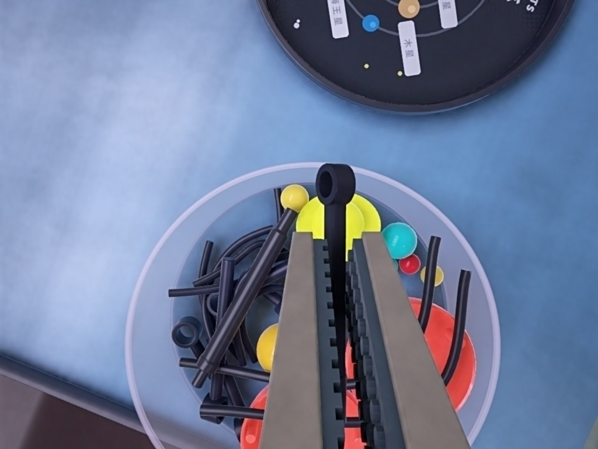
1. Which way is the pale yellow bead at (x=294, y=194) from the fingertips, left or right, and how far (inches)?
0.4 inches left
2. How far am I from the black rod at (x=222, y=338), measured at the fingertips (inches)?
3.2 inches
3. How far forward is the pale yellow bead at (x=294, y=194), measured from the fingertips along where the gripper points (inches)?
2.8 inches
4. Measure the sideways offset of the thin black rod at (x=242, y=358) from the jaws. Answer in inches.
1.2 inches left
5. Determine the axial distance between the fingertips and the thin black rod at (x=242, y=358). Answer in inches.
1.6 inches
